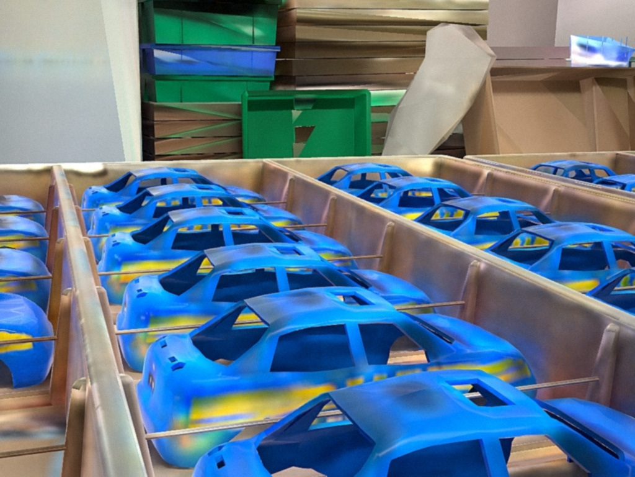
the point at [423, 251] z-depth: 14.0 in
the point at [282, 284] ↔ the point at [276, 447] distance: 4.4 in
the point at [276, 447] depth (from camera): 7.7 in
